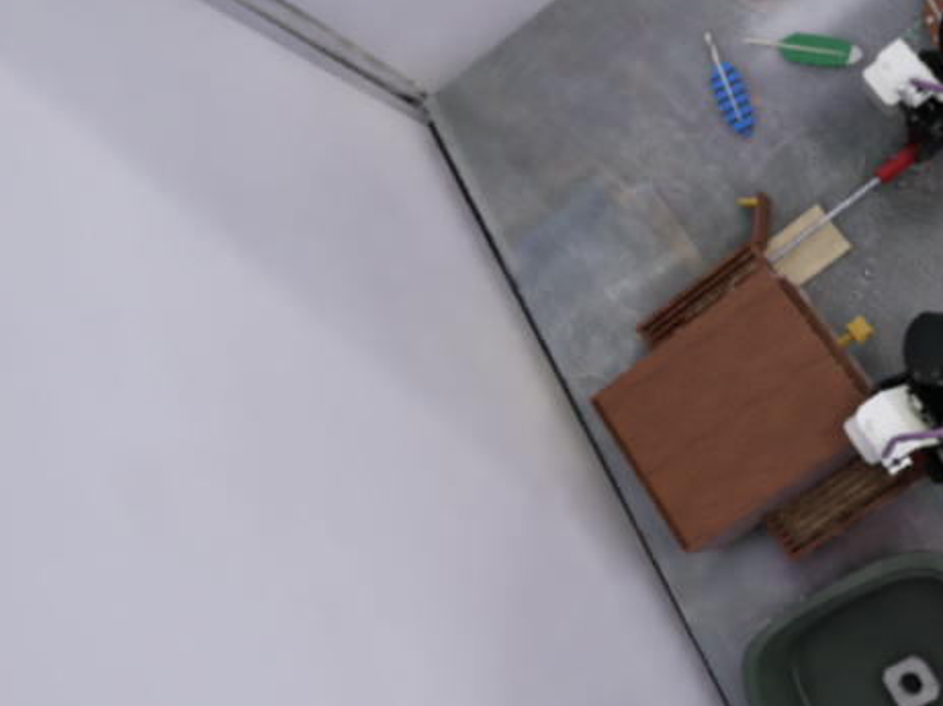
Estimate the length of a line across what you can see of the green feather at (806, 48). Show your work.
Physical size ≈ 13.0 cm
Opposite edges: (744, 41), (863, 56)
Size in pixels = √((863 - 744)² + (56 - 41)²) = 120 px
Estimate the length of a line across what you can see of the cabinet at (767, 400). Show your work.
Physical size ≈ 29.7 cm
Opposite edges: (693, 282), (848, 529)
Size in pixels = √((848 - 693)² + (529 - 282)²) = 292 px
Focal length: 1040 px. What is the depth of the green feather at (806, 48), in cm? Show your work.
Distance from the camera = focal length × physical size / size in pixels = 1040 × 13.0 / 120 = 112.7 cm
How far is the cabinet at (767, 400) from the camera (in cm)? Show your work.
Distance from the camera = focal length × physical size / size in pixels = 1040 × 29.7 / 292 = 105.8 cm
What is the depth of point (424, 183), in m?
1.322
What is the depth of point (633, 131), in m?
1.210
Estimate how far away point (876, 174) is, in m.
1.041
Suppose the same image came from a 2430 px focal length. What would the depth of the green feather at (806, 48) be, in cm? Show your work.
Distance from the camera = focal length × physical size / size in pixels = 2430 × 13.0 / 120 = 263.2 cm
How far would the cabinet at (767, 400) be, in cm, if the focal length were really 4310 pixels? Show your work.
Distance from the camera = focal length × physical size / size in pixels = 4310 × 29.7 / 292 = 438.4 cm
